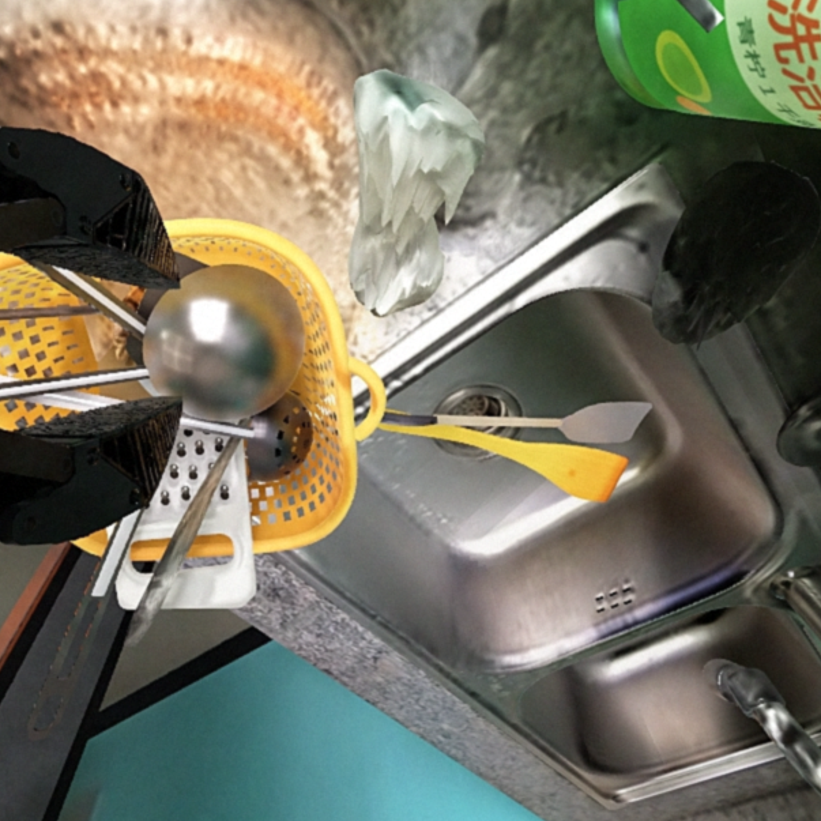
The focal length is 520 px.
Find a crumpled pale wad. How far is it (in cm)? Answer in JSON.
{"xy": [390, 259], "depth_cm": 31.3}
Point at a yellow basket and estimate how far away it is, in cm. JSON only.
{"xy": [326, 515], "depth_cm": 35.7}
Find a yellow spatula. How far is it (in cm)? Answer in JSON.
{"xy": [583, 478], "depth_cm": 62.7}
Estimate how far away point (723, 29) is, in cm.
18.3
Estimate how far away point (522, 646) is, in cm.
59.7
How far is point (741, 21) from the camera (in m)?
0.17
